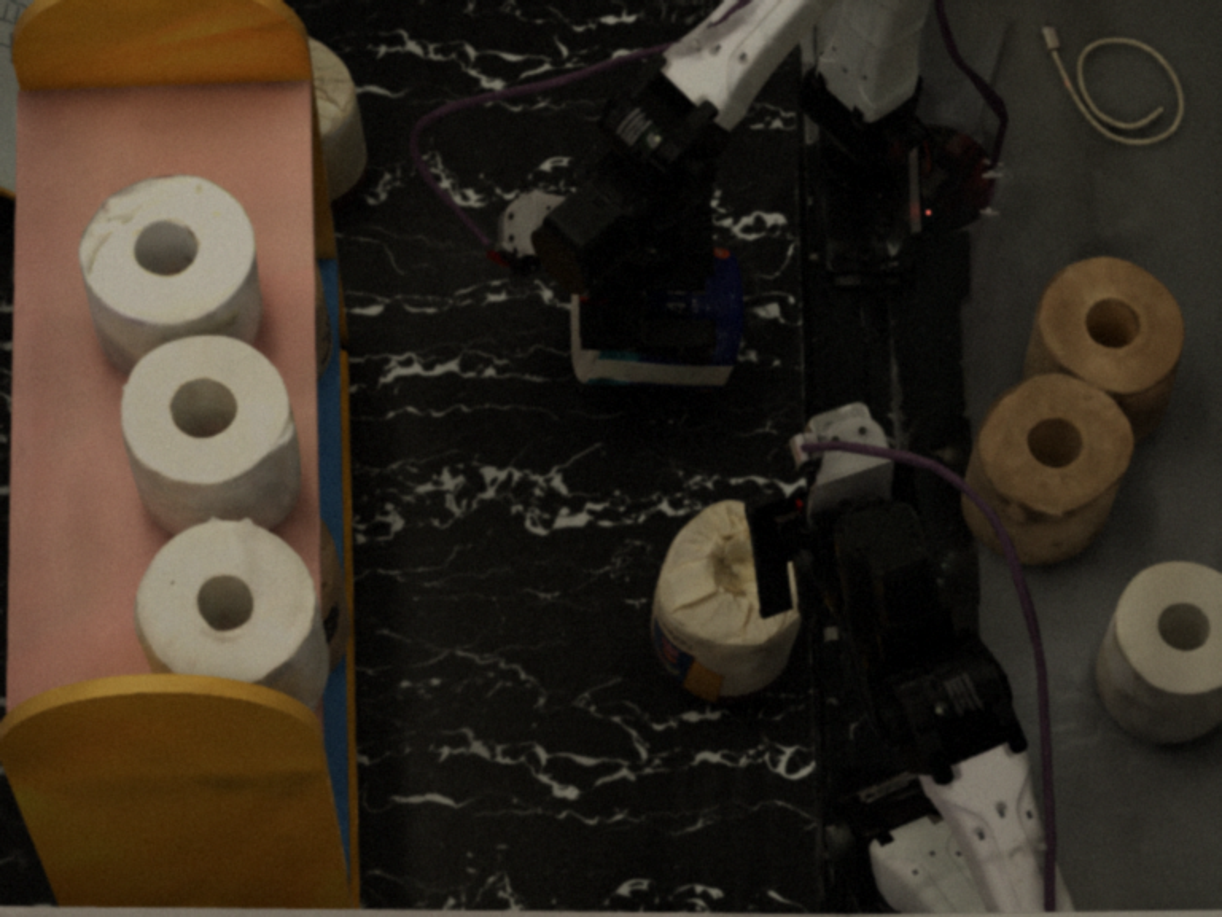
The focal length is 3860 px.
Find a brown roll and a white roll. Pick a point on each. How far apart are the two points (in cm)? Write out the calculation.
Brown roll: pixel (1084, 304), depth ≈ 292.1 cm
White roll: pixel (147, 255), depth ≈ 251.6 cm
Difference in the image plane ≈ 66.0 cm
Depth difference = 292.1 - 251.6 = 40.5 cm
Distance = sqrt(difference in the image plane^2 + depth difference^2) = sqrt(66.0^2 + 40.5^2) = 77.4 cm
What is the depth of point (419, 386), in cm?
300.2
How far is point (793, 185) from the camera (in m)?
3.079
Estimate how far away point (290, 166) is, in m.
2.618
